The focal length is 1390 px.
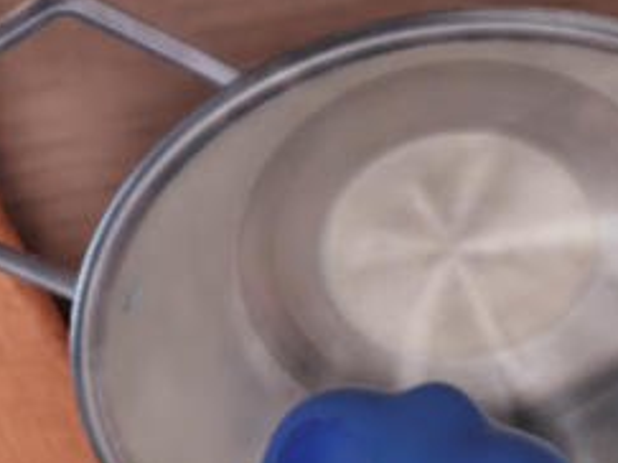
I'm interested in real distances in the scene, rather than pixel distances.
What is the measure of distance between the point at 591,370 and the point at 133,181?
0.080 meters

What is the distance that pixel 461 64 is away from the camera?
0.556 feet

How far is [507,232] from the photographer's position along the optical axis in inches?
7.36

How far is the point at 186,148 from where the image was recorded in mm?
146

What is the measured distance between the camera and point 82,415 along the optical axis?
16.8 centimetres

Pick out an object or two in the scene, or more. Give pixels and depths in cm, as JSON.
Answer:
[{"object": "silver pot", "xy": [441, 217], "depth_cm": 18.6}]

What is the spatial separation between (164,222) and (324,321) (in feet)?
0.121

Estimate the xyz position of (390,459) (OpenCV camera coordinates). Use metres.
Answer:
(0.008, 0.021, 0.128)

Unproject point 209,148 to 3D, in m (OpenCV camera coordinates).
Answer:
(-0.011, -0.010, 0.162)

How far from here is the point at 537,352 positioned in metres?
0.198

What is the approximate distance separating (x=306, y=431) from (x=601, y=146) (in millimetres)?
66

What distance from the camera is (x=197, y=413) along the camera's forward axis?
0.186 metres

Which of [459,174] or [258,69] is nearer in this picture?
[258,69]

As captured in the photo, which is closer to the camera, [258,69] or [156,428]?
[258,69]

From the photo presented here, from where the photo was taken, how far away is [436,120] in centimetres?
17.7

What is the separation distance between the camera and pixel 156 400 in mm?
179

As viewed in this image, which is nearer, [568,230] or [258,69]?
[258,69]

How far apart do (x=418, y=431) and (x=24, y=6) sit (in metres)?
0.057
